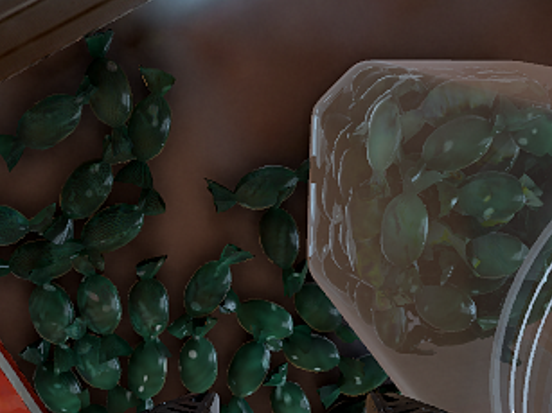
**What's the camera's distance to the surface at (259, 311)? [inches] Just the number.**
14.1

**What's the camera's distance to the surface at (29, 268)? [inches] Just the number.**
13.0

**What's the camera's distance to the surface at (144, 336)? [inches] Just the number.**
13.9

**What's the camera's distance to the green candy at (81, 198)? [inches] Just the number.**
12.9

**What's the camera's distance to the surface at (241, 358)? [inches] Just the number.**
14.3

